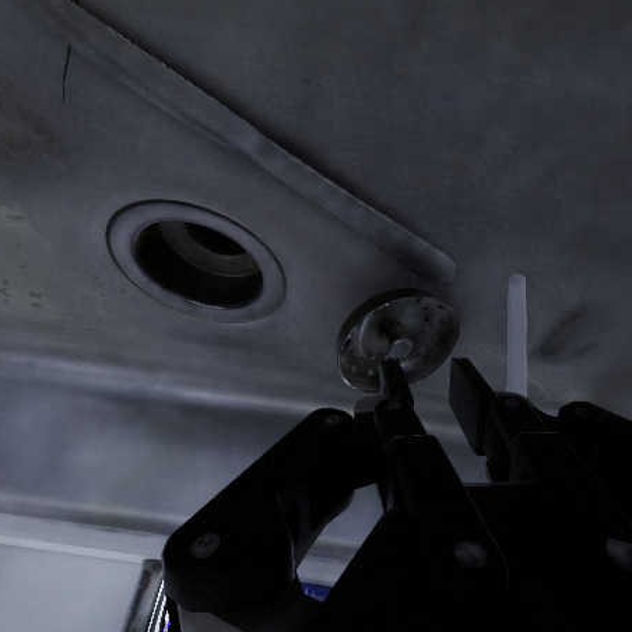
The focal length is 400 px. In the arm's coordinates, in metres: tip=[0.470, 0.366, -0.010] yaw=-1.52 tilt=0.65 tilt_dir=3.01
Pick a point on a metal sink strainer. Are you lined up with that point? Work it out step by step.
Metal sink strainer: at (374, 323)
Spot straight below the gripper: (426, 250)
Gap right in the picture ≈ -0.025 m
Gap up in the picture ≈ -0.052 m
Picture right, in the arm's axes = (cos(yaw), sin(yaw)) = (cos(-1.52), sin(-1.52)) = (0.051, -0.999)
Picture up, in the arm's axes = (-sin(yaw), cos(yaw)) = (0.999, 0.051)
Move = gap right × picture right + gap up × picture up = -0.025 × (0.051, -0.999) + (-0.052) × (0.999, 0.051) = (-0.053, 0.022) m
New position = tip + move = (0.470, 0.366) + (-0.053, 0.022) = (0.417, 0.388) m
Length of the move = √((-0.053)² + 0.022²) = 0.057 m
Lined up (within 0.02 m)? 0.057 ≥ 0.02, so no
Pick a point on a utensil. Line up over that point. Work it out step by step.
Utensil: at (176, 92)
Spot straight below the gripper: (426, 250)
Gap right in the picture ≈ -0.113 m
Gap up in the picture ≈ 0.074 m
Picture right, in the arm's axes = (cos(yaw), sin(yaw)) = (cos(-1.52), sin(-1.52)) = (0.051, -0.999)
Picture up, in the arm's axes = (-sin(yaw), cos(yaw)) = (0.999, 0.051)
Move = gap right × picture right + gap up × picture up = -0.113 × (0.051, -0.999) + 0.074 × (0.999, 0.051) = (0.068, 0.117) m
New position = tip + move = (0.470, 0.366) + (0.068, 0.117) = (0.538, 0.483) m
Length of the move = √(0.068² + 0.117²) = 0.135 m
Lined up before the move (within 0.02 m)? 0.135 ≥ 0.02, so no
